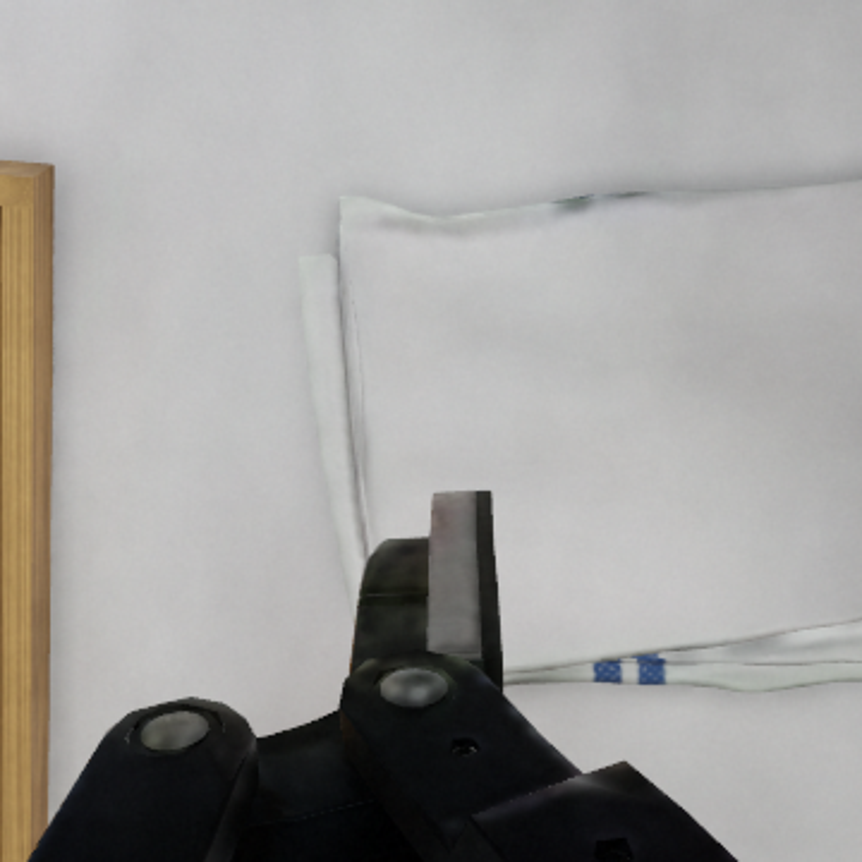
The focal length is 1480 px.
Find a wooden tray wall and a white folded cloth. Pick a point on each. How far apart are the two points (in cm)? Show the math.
Wooden tray wall: at (34, 391), depth ≈ 40.2 cm
White folded cloth: at (686, 484), depth ≈ 43.1 cm
Difference in the image plane ≈ 18.4 cm
Depth difference = 43.1 - 40.2 = 2.9 cm
Straight-line distance = √(difference in the image plane² + depth difference²) = √(18.4² + 2.9²) = 18.6 cm
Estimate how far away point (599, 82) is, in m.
0.401
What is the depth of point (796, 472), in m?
0.431
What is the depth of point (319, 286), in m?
0.415
